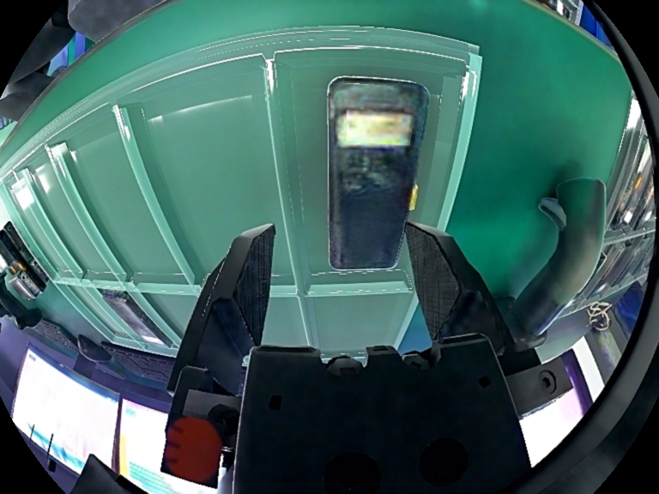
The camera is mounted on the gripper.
The camera is separated from the point at 330,135 by 103 millimetres.
Of the point at 559,216 and the point at 420,286, the one in front from the camera's view is the point at 420,286.
The vector from the point at 468,208 to the point at 465,277 has a length of 112 millimetres.
Of the point at 340,204 and the point at 465,277, the camera is closer to the point at 465,277.
The point at 468,208 is at a depth of 151 millimetres.
The point at 459,198 has a depth from the camera of 146 millimetres.
